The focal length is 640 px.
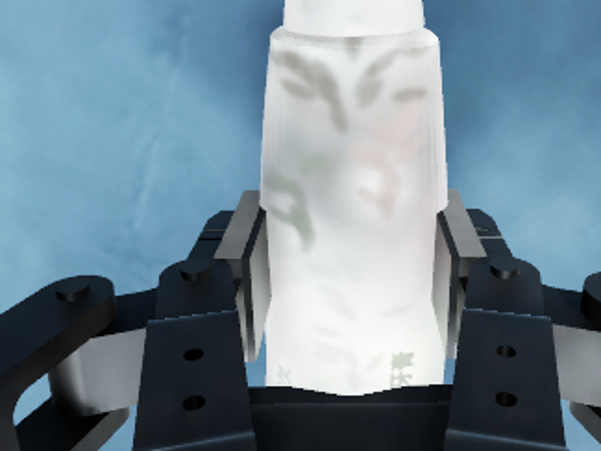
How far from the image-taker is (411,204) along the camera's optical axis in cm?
12.8

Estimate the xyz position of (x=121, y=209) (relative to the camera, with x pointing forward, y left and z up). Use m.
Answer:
(0.199, 0.053, 0.005)

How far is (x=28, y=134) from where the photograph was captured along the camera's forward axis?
191mm

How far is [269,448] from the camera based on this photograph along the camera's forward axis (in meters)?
0.076

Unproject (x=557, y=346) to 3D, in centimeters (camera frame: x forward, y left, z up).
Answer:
(10.3, -4.2, -2.0)

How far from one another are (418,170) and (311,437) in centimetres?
6.3

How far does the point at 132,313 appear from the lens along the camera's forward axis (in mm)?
111

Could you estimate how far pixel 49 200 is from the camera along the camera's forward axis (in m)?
0.200

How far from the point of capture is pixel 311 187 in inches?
4.96

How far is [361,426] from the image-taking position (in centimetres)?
7.8

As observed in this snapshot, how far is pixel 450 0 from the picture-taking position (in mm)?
166

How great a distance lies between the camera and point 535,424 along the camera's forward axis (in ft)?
0.223

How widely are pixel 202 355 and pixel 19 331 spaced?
3.2 cm

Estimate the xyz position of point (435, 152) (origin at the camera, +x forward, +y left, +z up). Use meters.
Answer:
(0.126, -0.027, 0.015)

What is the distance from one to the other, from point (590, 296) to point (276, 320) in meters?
0.074
